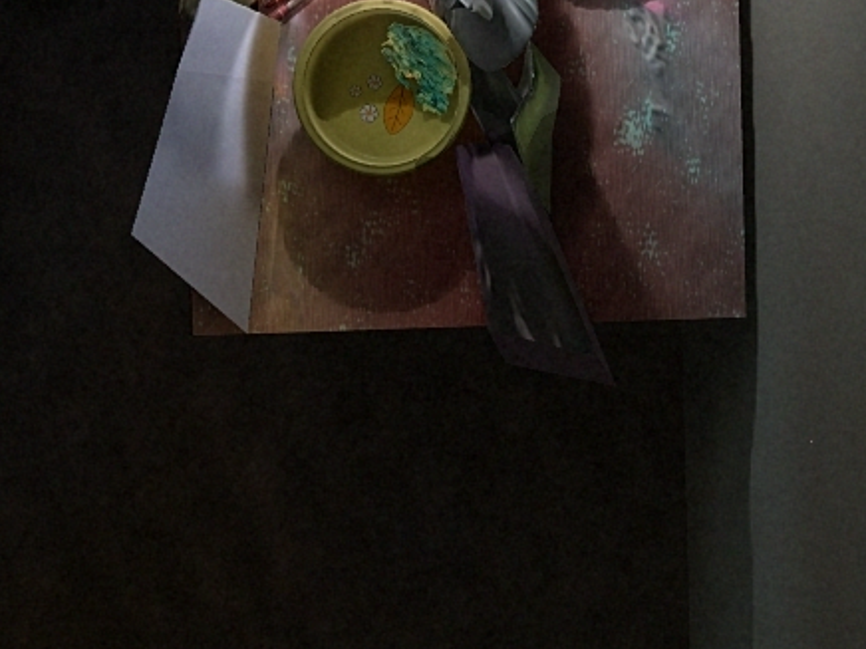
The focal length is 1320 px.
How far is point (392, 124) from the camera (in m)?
1.805
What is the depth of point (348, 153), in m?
1.791
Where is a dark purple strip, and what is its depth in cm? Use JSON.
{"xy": [537, 306], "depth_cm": 176.3}
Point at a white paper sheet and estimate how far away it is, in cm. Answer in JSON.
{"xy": [219, 82], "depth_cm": 174.5}
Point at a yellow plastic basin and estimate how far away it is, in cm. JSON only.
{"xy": [394, 128], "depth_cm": 180.6}
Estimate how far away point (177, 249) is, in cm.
175.4
